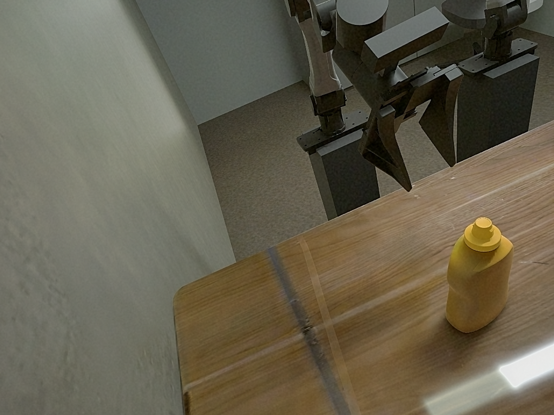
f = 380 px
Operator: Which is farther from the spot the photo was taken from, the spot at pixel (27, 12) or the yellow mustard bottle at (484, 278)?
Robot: The spot at pixel (27, 12), by depth.
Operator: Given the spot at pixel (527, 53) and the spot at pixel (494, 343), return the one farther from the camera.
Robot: The spot at pixel (527, 53) is the more distant one.
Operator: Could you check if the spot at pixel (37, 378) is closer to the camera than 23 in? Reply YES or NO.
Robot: YES
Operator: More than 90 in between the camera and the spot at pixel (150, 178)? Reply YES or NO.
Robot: NO
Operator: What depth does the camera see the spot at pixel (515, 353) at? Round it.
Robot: The camera is 21 in from the spot at pixel (515, 353).
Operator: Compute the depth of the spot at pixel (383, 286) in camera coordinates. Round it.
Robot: About 26 in from the camera.
